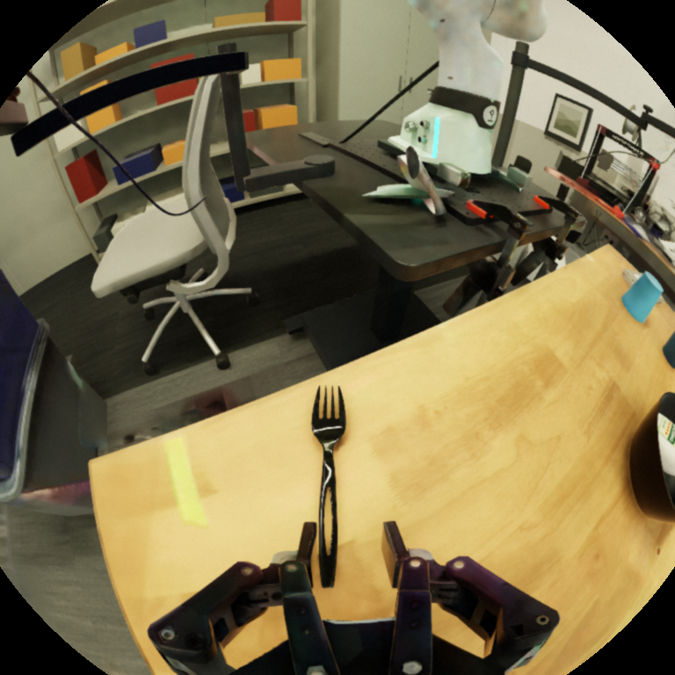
wrist-cam fingertip alignment to the black fork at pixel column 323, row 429:
Left 1.8 centimeters, then up 4.5 centimeters.
remaining fingertip advance to the black fork:
8.2 centimeters.
gripper proximity winner the spot at pixel column 465, row 217 vs the spot at pixel column 353, row 586:
The spot at pixel column 353, row 586.
tool-frame move to the spot at pixel column 595, row 368:
Right 34.9 centimeters, then up 8.0 centimeters, then forward 13.1 centimeters.
